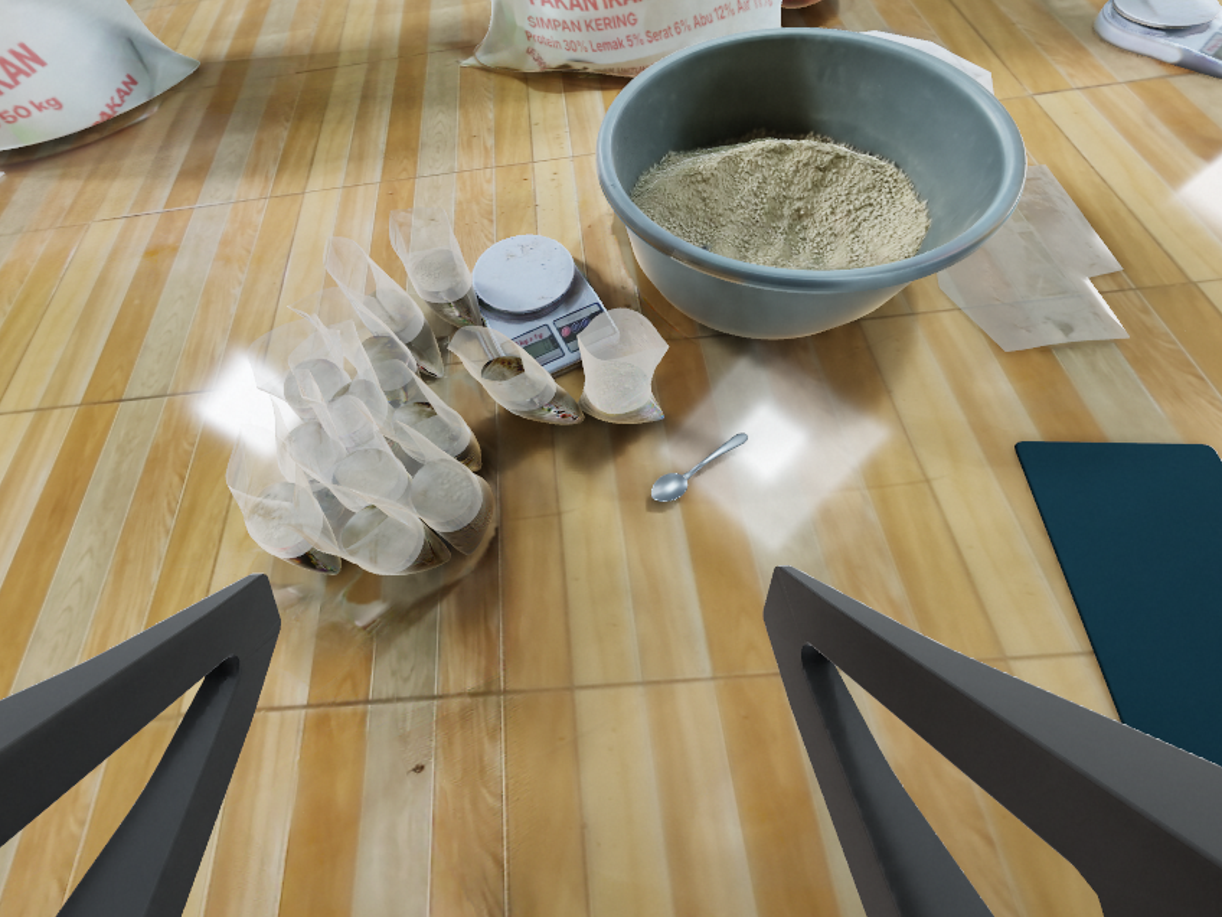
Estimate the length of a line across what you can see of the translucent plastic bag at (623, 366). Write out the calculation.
Actual size ~ 7.0 cm
Opposite edges: (583, 366), (657, 366)
Size in the image = 657 - 583 = 74 px
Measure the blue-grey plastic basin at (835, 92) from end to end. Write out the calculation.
Actual size ~ 42.1 cm
Opposite edges: (634, 253), (974, 79)
Size in the image = sqrt((974 - 634)**2 + (253 - 79)**2) = 382 px
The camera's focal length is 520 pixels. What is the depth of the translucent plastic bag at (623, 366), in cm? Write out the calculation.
Depth = focal length * actual size / size in the image = 520 * 7.0 / 74 = 49.2 cm
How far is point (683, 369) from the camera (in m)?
0.65
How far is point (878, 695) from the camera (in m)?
0.07
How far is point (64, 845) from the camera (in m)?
0.48
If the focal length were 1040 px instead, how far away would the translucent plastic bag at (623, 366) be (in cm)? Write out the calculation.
Depth = focal length * actual size / size in the image = 1040 * 7.0 / 74 = 98.4 cm
